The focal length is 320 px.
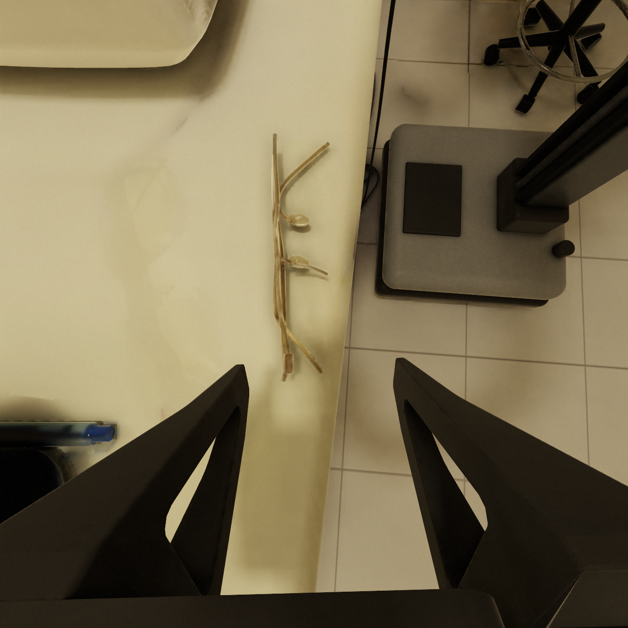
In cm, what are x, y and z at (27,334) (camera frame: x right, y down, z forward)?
(-15.7, 1.1, 17.5)

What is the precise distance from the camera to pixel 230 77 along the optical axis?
7.59 inches

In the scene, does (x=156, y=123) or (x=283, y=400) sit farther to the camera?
(x=156, y=123)

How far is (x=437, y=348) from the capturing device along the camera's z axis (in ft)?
3.20

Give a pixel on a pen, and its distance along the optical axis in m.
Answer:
[13, 434], 0.158 m

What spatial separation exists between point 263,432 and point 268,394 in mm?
19

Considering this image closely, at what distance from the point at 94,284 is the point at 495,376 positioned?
1050 mm

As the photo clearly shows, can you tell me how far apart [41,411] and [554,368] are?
1181mm

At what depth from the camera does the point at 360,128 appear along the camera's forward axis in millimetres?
189

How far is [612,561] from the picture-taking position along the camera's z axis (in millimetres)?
39

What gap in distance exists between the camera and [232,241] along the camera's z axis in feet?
0.59

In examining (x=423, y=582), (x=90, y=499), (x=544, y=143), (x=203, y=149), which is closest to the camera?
(x=90, y=499)

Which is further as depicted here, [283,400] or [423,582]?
[423,582]

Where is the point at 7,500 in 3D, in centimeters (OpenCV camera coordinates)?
(-13.8, 8.4, 14.3)

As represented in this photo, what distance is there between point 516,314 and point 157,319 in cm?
107.9

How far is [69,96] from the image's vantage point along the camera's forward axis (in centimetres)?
19.4

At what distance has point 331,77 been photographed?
0.19 metres

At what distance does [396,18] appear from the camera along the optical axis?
113.6 cm

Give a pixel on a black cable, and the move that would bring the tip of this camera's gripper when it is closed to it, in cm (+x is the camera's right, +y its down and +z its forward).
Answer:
(390, 21), offset (11.1, -45.3, 35.1)

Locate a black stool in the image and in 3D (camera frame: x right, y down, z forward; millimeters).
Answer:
[570,31], at (767, -847, 952)
